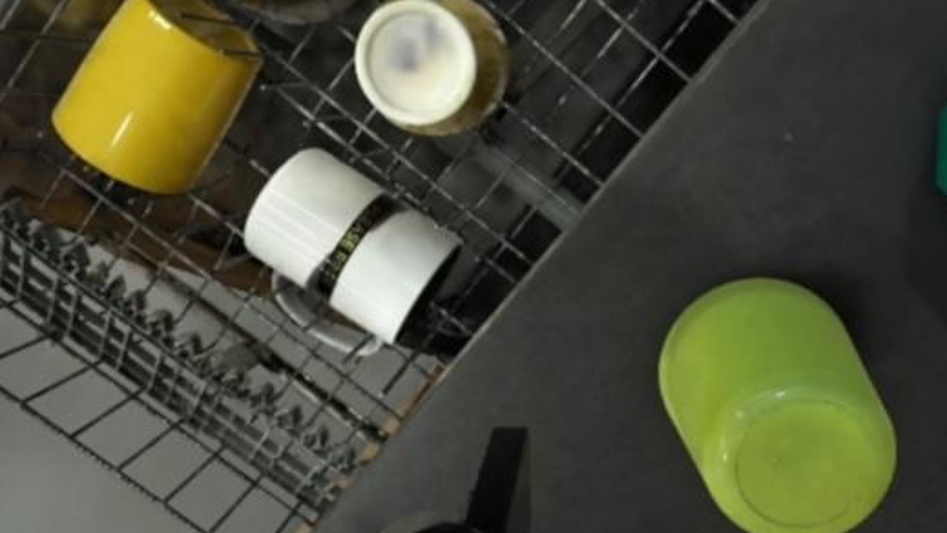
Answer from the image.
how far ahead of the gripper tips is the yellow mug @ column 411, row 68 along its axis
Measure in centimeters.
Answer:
about 29.5 centimeters
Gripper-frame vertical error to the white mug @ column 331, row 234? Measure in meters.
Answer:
0.025 meters down
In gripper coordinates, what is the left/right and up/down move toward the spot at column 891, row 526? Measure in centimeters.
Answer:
9.3 centimeters to the right, then 11.0 centimeters down
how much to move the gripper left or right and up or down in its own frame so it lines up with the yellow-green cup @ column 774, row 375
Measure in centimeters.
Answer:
2.2 centimeters to the right, then 1.4 centimeters down
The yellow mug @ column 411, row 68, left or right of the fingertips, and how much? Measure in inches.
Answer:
5.1 inches to the left
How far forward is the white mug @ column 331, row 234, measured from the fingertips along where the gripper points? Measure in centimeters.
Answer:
about 33.5 centimeters
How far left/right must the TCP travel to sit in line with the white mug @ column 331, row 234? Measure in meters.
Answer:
0.193 meters to the left
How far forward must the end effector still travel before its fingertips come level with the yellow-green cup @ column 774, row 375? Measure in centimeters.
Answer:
about 7.5 centimeters
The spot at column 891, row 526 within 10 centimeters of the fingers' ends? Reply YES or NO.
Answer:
NO
